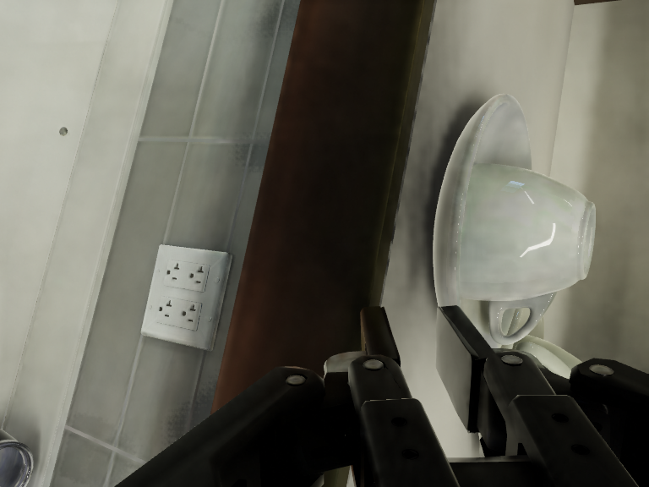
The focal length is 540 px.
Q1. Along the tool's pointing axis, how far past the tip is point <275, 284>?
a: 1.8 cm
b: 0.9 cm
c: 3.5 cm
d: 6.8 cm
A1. c

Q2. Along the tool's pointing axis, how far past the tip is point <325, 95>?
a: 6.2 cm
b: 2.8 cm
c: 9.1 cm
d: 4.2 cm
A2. a

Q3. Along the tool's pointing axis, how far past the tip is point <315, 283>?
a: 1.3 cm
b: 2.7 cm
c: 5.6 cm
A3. b

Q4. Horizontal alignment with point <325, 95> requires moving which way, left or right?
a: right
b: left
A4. b

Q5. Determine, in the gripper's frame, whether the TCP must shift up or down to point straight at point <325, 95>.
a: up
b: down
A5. a

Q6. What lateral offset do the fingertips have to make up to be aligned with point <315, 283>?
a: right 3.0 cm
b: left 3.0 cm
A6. b

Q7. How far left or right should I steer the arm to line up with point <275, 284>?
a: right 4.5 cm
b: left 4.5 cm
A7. b

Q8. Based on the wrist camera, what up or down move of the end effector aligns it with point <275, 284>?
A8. Up 0.5 cm

